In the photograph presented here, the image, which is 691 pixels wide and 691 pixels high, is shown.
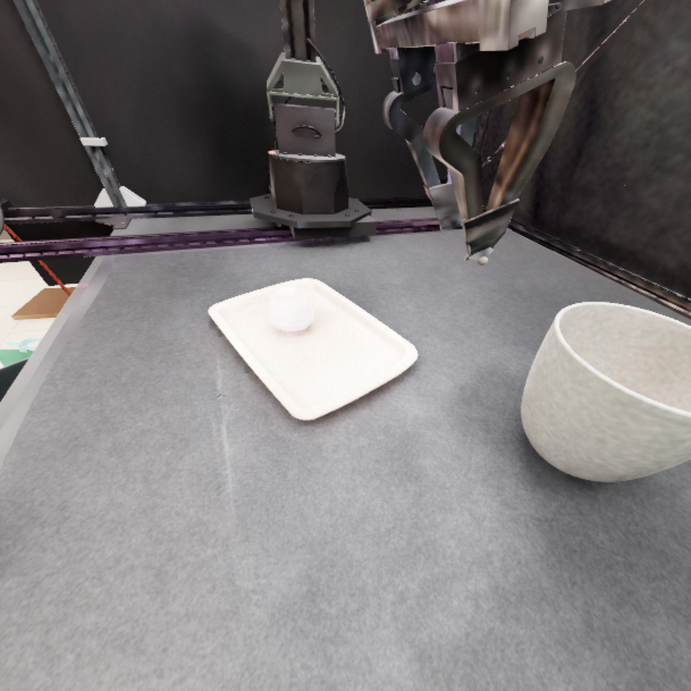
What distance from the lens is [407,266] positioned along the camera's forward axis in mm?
472

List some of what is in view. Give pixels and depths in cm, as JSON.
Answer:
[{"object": "grey cup", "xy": [606, 396], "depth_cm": 13.1}, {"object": "plate", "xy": [356, 363], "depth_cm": 28.4}]

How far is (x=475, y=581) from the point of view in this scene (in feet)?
0.46

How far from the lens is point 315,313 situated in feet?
1.17

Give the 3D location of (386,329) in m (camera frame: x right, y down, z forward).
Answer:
(0.048, -0.014, 0.312)

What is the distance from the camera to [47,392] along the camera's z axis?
265 mm

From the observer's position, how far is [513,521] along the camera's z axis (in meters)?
0.17

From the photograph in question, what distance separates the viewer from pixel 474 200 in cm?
14.0

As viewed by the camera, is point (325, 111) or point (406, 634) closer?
point (406, 634)

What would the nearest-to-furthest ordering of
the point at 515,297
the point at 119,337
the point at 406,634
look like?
the point at 406,634 → the point at 119,337 → the point at 515,297

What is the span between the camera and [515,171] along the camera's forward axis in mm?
133

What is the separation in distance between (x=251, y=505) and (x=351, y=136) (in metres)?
0.72

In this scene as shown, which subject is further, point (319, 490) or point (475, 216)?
point (319, 490)

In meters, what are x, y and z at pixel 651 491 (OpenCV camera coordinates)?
(0.221, 0.106, 0.174)

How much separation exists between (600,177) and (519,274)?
0.21m

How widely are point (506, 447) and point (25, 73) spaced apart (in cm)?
79.8

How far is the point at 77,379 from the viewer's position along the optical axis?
276mm

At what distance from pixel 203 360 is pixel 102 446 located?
0.330 ft
